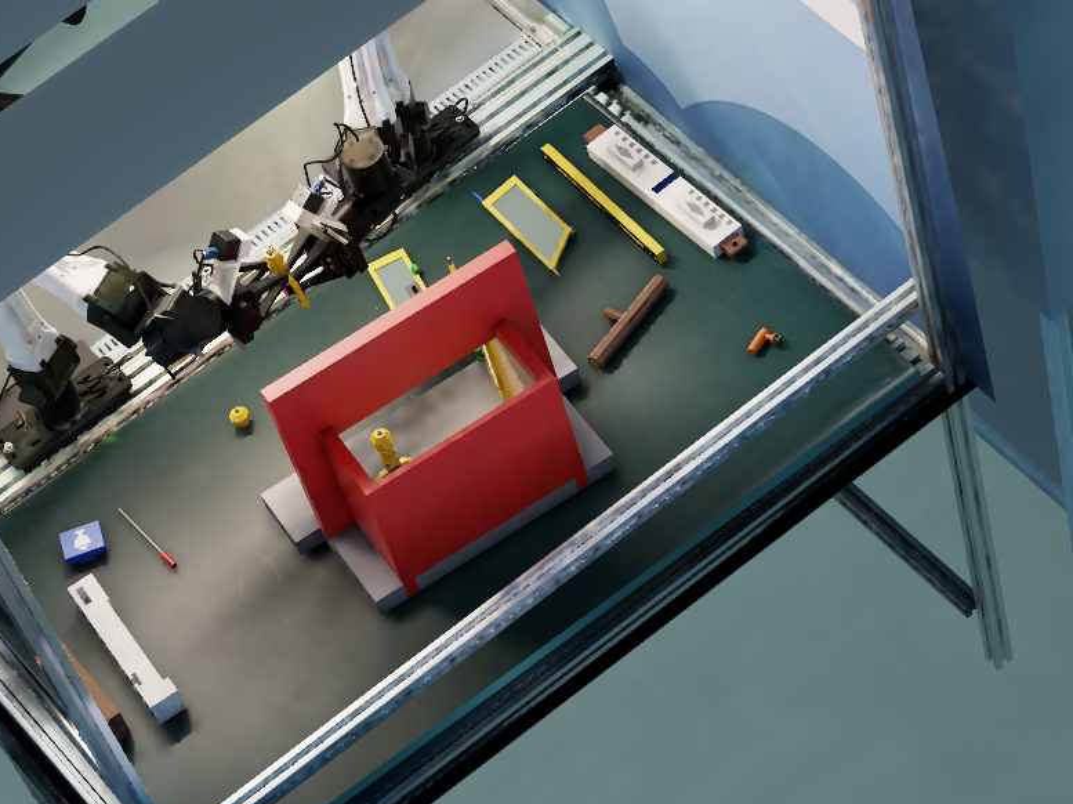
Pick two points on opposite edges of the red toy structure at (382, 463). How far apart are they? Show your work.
Physical span ≈ 44.3 cm
Endpoints: (280, 527), (564, 352)
Apparent span = sqrt((564 - 280)^2 + (527 - 352)^2) = 334 px
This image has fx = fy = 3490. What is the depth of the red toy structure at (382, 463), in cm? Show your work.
Depth = focal length * physical span / apparent span = 3490 * 44.3 / 334 = 462.9 cm
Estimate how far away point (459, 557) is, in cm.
449.0
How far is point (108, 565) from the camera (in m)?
4.643
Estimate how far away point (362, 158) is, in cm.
450.4
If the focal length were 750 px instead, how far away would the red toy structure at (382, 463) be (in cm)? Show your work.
Depth = focal length * physical span / apparent span = 750 * 44.3 / 334 = 99.5 cm
